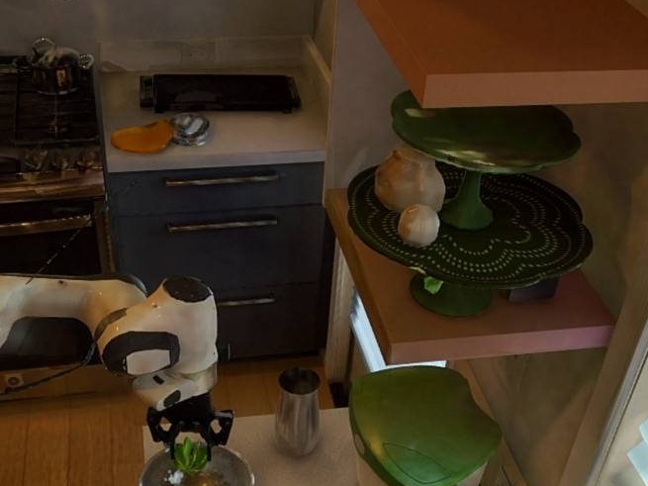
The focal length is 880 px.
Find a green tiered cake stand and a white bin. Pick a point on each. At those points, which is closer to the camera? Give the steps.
Green tiered cake stand: pixel (546, 243), depth ≈ 108.1 cm
White bin: pixel (428, 464), depth ≈ 136.0 cm
Depths: 108.1 < 136.0
Answer: green tiered cake stand
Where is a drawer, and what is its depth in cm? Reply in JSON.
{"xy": [190, 197], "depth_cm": 265.0}
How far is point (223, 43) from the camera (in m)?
2.99
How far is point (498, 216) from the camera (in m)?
1.12
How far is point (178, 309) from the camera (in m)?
1.24
